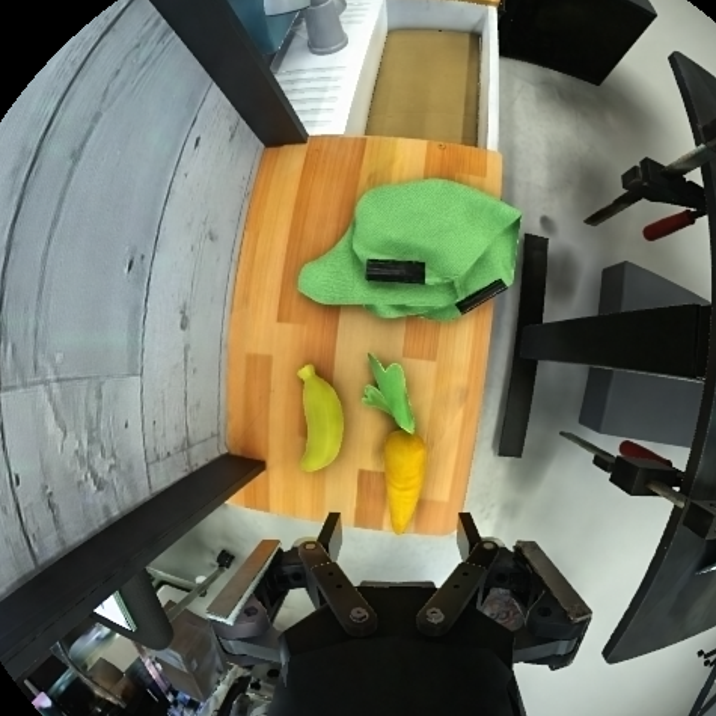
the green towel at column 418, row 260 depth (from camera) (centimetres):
27.6
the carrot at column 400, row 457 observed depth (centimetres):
25.8
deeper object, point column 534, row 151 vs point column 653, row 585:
point column 534, row 151
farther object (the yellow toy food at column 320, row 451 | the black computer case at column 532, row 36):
black computer case
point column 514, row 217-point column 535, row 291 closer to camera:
point column 514, row 217
